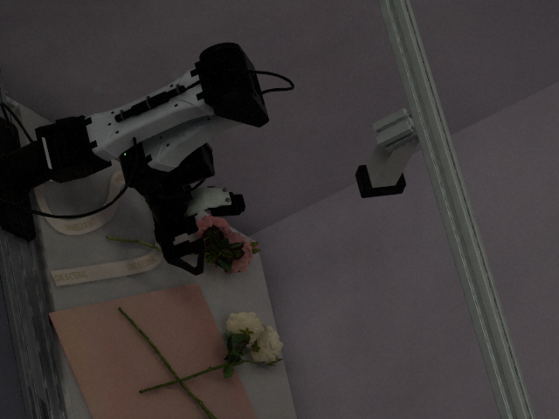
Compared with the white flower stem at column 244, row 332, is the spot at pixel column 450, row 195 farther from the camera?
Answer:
No.
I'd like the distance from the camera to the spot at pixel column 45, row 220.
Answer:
3.41 m.
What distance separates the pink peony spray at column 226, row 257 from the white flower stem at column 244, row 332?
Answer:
0.13 m.
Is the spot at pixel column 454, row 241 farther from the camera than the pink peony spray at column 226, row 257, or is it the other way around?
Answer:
The pink peony spray at column 226, row 257.
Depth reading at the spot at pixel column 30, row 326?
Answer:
3.21 m.
